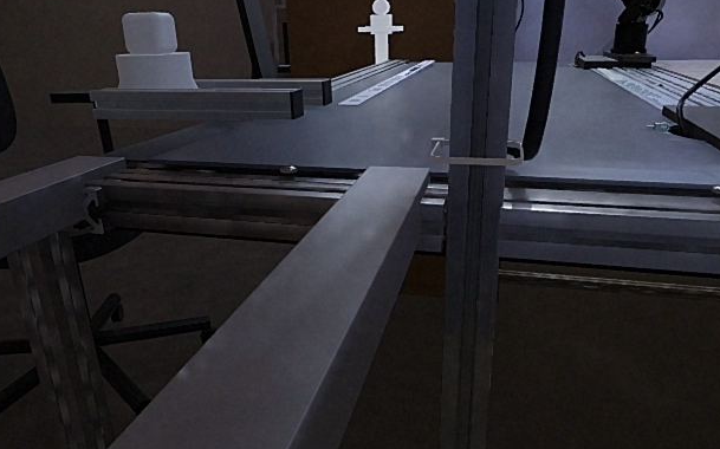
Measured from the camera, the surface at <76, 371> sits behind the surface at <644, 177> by 94 mm.
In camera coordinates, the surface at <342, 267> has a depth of 207 mm.
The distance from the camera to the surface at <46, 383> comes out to 416 mm.
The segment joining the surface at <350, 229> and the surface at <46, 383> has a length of 311 mm.
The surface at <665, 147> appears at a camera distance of 397 mm.
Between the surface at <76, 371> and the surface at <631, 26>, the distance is 1151 mm.
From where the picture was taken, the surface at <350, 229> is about 245 mm away.
